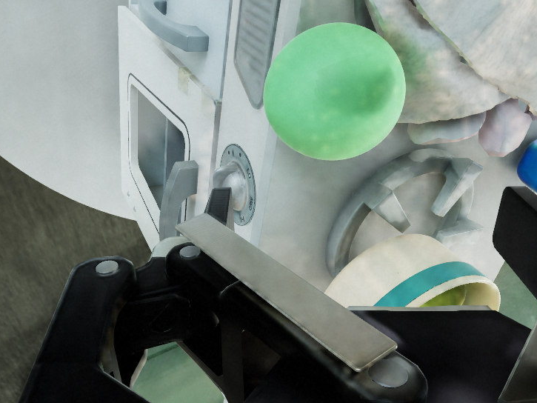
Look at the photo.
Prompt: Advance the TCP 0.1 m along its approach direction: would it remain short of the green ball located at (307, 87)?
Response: No

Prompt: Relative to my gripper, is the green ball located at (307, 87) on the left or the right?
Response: left

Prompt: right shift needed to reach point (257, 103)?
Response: No

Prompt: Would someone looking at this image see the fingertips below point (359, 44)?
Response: Yes

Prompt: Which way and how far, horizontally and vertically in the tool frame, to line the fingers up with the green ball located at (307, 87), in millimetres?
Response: left by 14, up by 23

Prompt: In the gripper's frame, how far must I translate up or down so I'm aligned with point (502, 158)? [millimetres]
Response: down by 72

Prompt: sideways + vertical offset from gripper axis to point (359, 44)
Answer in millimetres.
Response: right by 9, up by 40

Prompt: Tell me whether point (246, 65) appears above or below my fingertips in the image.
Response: Above

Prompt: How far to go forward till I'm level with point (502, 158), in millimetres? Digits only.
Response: 225

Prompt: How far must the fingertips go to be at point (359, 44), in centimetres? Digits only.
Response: 8.2

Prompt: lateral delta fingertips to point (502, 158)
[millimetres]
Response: right by 161

